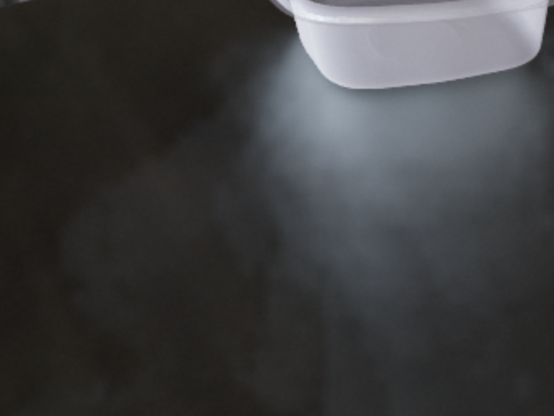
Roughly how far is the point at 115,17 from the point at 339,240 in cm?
31.5

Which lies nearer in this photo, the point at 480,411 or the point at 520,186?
the point at 480,411

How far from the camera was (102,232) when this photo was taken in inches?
19.11

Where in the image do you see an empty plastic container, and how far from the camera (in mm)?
(372, 28), 546 mm

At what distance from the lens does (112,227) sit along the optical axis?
0.488 metres

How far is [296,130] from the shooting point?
0.549 metres

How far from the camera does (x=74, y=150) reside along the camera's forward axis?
554mm

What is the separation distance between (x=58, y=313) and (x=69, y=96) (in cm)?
20.4

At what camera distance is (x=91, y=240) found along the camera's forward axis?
48.1 cm

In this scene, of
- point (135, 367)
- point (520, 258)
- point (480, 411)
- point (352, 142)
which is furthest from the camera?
point (352, 142)

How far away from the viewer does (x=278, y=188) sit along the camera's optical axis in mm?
502

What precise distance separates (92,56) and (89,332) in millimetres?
273

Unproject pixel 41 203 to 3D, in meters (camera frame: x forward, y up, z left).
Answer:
(0.513, 0.003, 0.112)

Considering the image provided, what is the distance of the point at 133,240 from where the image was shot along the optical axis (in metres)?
0.477

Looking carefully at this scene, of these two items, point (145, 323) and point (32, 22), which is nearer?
point (145, 323)

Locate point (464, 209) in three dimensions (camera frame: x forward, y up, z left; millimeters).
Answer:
(471, -1, -84)

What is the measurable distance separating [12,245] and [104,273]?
2.09 inches

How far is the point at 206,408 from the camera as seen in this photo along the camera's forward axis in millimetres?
383
